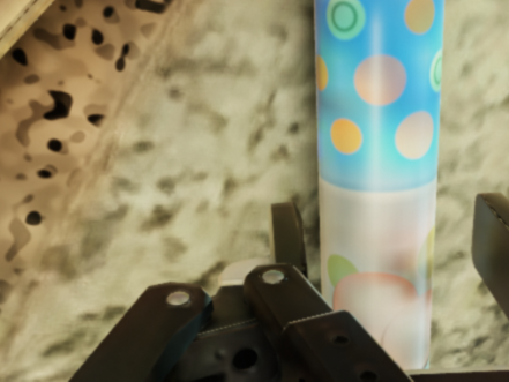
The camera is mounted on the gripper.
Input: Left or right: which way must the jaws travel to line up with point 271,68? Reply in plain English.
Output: Relative to the end effector, point 271,68 falls on the left.
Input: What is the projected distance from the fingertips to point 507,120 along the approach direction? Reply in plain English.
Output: The approach-axis offset between the TCP and point 507,120 is 4.3 centimeters.
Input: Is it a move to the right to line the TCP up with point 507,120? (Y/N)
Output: Y
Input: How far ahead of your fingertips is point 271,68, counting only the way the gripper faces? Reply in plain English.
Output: Point 271,68 lies ahead of the gripper tips, along the gripper axis, by 1.2 centimeters.
